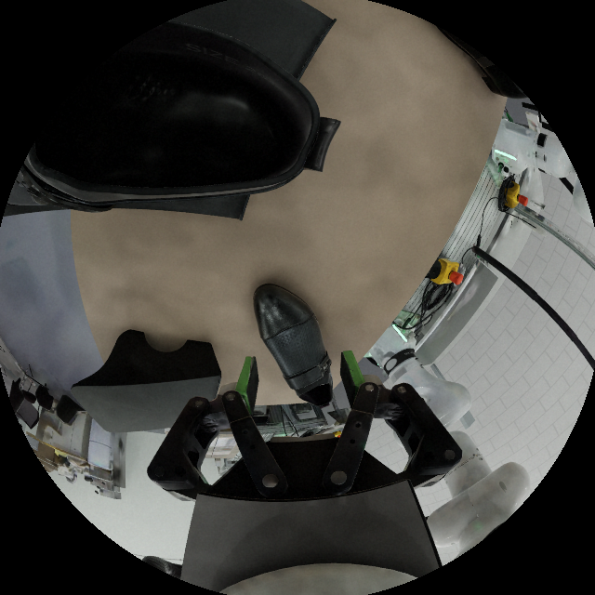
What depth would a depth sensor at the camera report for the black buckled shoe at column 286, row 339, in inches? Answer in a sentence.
The camera depth at the black buckled shoe at column 286, row 339 is 11.6 inches.
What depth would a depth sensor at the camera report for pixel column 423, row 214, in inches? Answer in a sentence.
The camera depth at pixel column 423, row 214 is 11.1 inches.
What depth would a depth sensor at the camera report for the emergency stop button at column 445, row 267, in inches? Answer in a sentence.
The camera depth at the emergency stop button at column 445, row 267 is 20.1 inches.
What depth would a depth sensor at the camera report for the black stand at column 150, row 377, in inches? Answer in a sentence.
The camera depth at the black stand at column 150, row 377 is 9.1 inches.
